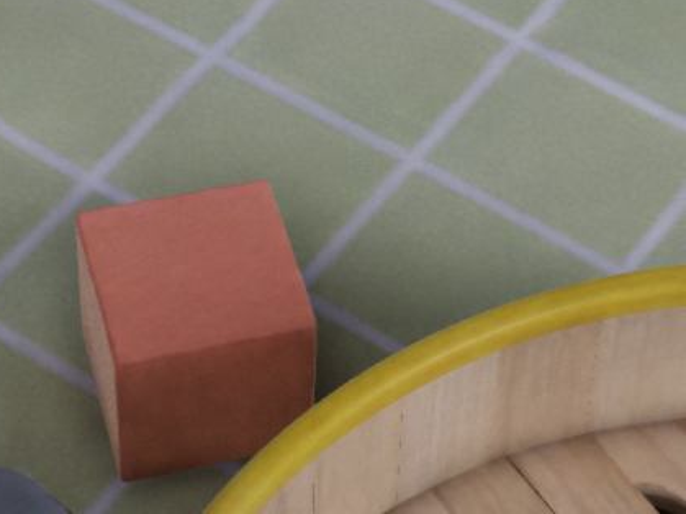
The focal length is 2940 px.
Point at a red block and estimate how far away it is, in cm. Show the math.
Pixel: (244, 323)
Endpoints: (172, 196), (227, 461)
Size in the image = √((227 - 172)² + (461 - 196)²) = 271 px
Real size ≈ 4.8 cm
Depth = focal length × real size / size in the image = 2940 × 4.8 / 271 = 52.1 cm
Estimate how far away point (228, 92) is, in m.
0.58
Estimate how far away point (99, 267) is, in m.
0.51
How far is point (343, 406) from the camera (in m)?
0.45
